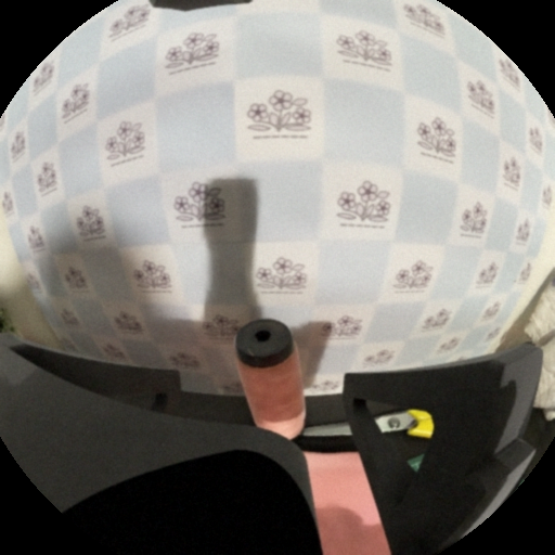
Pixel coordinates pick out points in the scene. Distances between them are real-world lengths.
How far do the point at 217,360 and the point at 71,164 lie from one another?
19.0 cm

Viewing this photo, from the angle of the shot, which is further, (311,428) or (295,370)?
(311,428)

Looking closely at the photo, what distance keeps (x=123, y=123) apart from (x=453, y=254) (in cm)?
21.9

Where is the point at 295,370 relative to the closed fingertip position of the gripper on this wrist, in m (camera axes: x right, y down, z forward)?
(0.018, 0.003, 0.029)

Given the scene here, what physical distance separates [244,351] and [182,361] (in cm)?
10.5

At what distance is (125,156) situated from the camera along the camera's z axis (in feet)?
0.296

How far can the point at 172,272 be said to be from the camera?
129mm

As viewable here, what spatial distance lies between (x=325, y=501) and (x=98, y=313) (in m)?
0.240

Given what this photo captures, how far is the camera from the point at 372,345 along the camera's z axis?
0.527 feet

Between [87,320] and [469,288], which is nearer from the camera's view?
[469,288]

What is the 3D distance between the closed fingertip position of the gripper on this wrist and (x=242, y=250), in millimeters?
73

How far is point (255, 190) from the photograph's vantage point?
102 mm

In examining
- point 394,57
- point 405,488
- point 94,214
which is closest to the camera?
point 405,488

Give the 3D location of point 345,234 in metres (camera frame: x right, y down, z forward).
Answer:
(0.036, -0.023, 0.112)

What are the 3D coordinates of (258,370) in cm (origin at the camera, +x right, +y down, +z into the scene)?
(-1.0, 4.8, 10.7)

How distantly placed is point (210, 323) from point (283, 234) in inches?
3.30

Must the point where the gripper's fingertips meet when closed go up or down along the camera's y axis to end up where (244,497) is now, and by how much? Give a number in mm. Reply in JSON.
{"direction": "up", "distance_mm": 26}

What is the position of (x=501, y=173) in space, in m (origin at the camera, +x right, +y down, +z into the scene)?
(0.157, -0.073, 0.084)

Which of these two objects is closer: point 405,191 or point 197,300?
point 405,191

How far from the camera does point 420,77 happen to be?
0.210ft

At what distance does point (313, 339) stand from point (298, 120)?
5.51 inches

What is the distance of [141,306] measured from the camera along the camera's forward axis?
14.4 cm

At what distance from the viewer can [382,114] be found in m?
0.078

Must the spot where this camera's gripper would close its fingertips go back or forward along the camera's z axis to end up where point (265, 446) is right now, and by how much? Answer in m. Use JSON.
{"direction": "back", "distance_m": 0.075}

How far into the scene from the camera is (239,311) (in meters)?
0.144

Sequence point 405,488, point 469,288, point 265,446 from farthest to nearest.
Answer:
1. point 469,288
2. point 405,488
3. point 265,446

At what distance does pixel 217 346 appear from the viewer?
0.163 m
